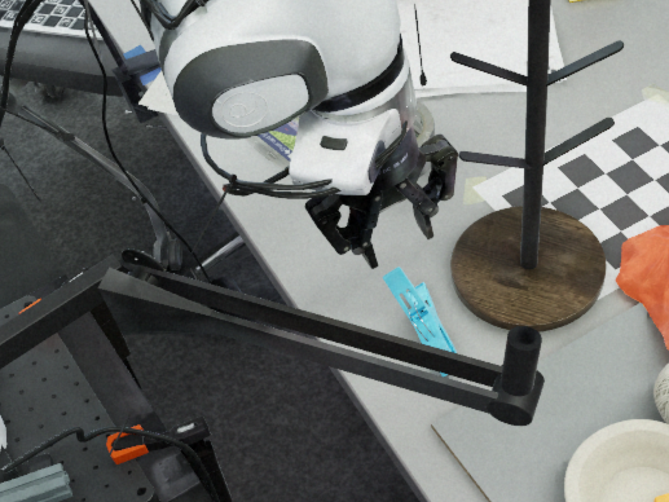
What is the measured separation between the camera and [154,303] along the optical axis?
0.632 metres

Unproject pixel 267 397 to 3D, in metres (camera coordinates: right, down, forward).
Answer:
(-0.125, 0.273, 2.030)

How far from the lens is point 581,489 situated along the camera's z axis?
1000 mm

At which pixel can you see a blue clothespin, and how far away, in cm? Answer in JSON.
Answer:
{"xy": [434, 333], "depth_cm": 113.2}

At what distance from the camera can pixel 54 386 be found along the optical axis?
1.109m

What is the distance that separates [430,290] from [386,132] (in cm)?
40.2

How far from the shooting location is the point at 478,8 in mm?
1507

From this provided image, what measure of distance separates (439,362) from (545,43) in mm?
449

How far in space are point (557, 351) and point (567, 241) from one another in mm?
144

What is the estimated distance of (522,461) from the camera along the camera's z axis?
106.3 centimetres

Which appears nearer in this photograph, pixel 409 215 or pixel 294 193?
pixel 294 193

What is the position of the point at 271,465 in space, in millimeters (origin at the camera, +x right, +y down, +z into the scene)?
(-113, 381, 1938)

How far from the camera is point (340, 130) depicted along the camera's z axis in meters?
0.845

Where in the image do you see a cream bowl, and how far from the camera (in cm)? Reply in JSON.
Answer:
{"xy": [604, 500], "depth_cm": 102.4}

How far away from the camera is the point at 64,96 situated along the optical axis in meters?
2.627

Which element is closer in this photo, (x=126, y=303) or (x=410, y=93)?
(x=126, y=303)

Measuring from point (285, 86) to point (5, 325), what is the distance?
10.22 inches

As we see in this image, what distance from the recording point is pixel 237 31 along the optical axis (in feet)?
2.508
